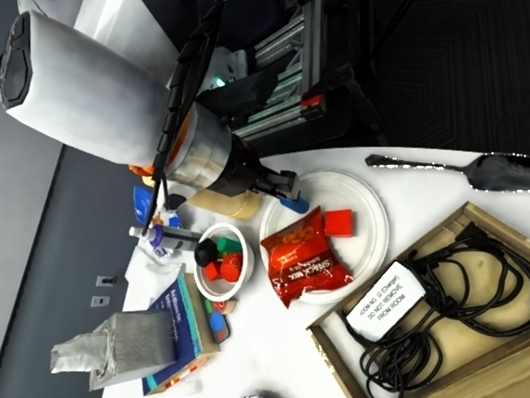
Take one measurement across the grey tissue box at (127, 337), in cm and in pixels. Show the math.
Real size ≈ 15.1 cm
Edge pixels: (124, 311), (134, 379)
Size in pixels = √((134 - 124)² + (379 - 311)²) = 69 px
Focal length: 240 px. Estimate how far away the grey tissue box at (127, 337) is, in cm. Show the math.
Distance from the camera = focal length × real size / size in pixels = 240 × 15.1 / 69 = 52.5 cm
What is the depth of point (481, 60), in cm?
95.2
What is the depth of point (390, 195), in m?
0.358
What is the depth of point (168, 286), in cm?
62.2
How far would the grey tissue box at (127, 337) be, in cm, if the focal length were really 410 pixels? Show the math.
Distance from the camera = focal length × real size / size in pixels = 410 × 15.1 / 69 = 89.7 cm
